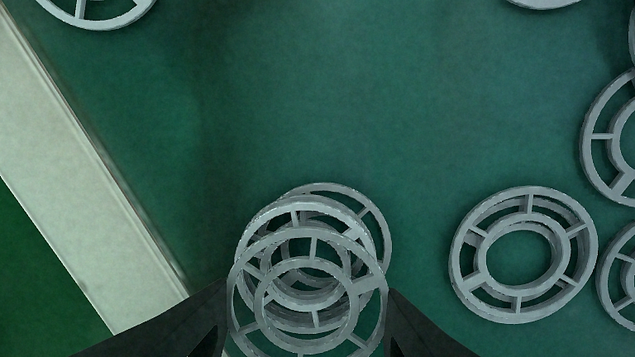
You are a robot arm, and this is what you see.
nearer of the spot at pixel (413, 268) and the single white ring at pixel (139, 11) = The single white ring at pixel (139, 11)
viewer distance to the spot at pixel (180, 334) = 7.6 centimeters
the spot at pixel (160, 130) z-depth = 13.1 centimeters
